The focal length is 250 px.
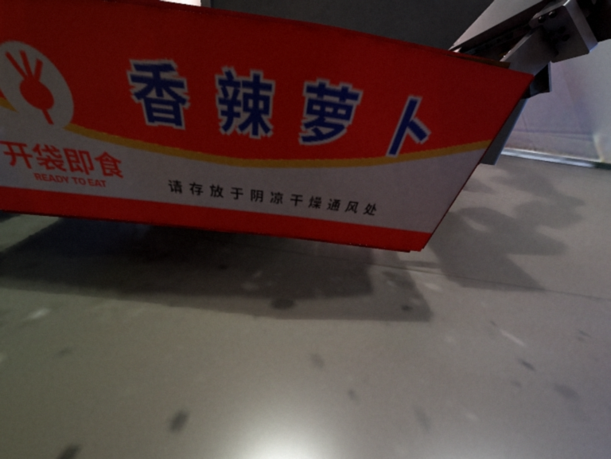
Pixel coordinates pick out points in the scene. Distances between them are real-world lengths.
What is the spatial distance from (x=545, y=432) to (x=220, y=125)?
0.247 metres

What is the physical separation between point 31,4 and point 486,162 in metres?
0.587

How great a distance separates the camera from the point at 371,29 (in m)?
0.390

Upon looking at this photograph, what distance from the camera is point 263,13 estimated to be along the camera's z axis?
392 mm

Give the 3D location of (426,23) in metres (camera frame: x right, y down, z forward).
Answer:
(0.184, -0.311, 0.381)

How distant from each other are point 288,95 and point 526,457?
0.725ft

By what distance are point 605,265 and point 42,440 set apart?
1.709ft

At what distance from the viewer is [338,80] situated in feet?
0.422

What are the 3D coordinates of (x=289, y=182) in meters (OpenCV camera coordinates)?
(-0.011, -0.030, 0.164)

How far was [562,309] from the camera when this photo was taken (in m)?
0.227

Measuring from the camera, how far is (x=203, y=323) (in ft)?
0.557

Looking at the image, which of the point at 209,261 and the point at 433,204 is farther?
the point at 209,261

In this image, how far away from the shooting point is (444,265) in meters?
0.265

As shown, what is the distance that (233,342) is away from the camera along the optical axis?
0.161 m

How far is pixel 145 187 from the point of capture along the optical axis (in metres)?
0.166

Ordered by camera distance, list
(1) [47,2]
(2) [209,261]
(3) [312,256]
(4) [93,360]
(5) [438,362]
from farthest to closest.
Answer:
(3) [312,256] > (2) [209,261] > (5) [438,362] > (4) [93,360] > (1) [47,2]

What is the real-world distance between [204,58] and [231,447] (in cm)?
18.6

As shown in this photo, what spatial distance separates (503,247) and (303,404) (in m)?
0.316

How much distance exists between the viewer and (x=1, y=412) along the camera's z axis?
0.117 meters

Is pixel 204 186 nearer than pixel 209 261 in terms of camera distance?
Yes

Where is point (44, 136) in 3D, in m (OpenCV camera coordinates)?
(-0.151, -0.054, 0.146)

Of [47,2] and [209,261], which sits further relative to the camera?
[209,261]

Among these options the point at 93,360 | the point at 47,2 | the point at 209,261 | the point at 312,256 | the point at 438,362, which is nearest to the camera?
the point at 47,2
